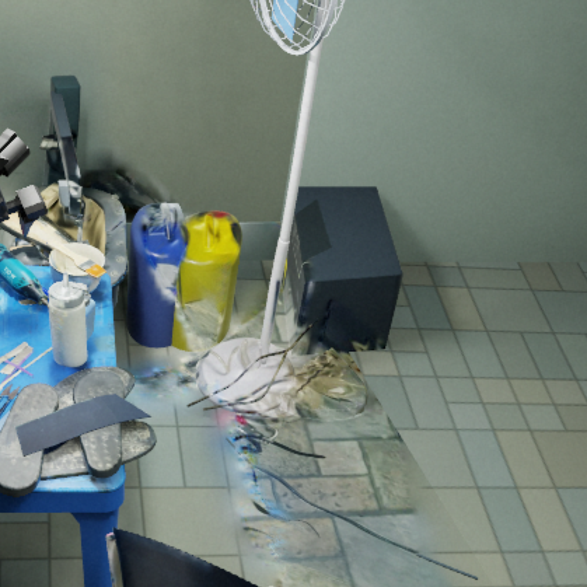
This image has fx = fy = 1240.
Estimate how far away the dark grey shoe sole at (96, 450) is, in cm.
215.4
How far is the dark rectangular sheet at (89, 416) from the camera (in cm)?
225.9
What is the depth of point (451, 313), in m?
3.49
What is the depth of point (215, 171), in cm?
331.5
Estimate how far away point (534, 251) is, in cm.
374.3
